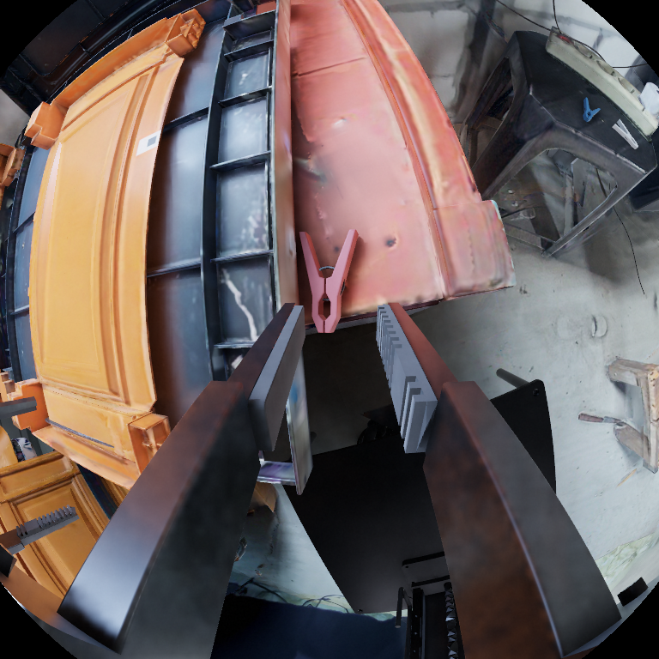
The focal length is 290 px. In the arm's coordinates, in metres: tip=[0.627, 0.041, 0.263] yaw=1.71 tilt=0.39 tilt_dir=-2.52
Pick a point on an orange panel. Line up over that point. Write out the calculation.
Orange panel: at (103, 232)
Going straight down, the gripper lands at: (383, 319)
Gap right in the image ≈ -0.164 m
Gap up in the image ≈ 0.062 m
Image right, in the arm's axes = (cos(yaw), sin(yaw)) = (cos(1.71), sin(1.71)) = (-0.139, 0.990)
Image up, in the arm's axes = (-sin(yaw), cos(yaw)) = (-0.990, -0.139)
Move = gap right × image right + gap up × image up = -0.164 × (-0.139, 0.990) + 0.062 × (-0.990, -0.139) = (-0.039, -0.171) m
Goal = tip + move = (0.627, 0.041) + (-0.039, -0.171) = (0.588, -0.130) m
Length of the move = √((-0.039)² + (-0.171)²) = 0.175 m
Lined up before the move (within 0.02 m)? 0.175 ≥ 0.02, so no
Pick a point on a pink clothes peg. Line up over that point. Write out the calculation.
Pink clothes peg: at (316, 279)
Going straight down, the gripper lands at: (383, 319)
Gap right in the image ≈ -0.020 m
Gap up in the image ≈ 0.020 m
Image right, in the arm's axes = (cos(yaw), sin(yaw)) = (cos(1.71), sin(1.71)) = (-0.139, 0.990)
Image up, in the arm's axes = (-sin(yaw), cos(yaw)) = (-0.990, -0.139)
Move = gap right × image right + gap up × image up = -0.020 × (-0.139, 0.990) + 0.020 × (-0.990, -0.139) = (-0.017, -0.023) m
Goal = tip + move = (0.627, 0.041) + (-0.017, -0.023) = (0.610, 0.018) m
Length of the move = √((-0.017)² + (-0.023)²) = 0.029 m
Lined up before the move (within 0.02 m)? 0.029 ≥ 0.02, so no
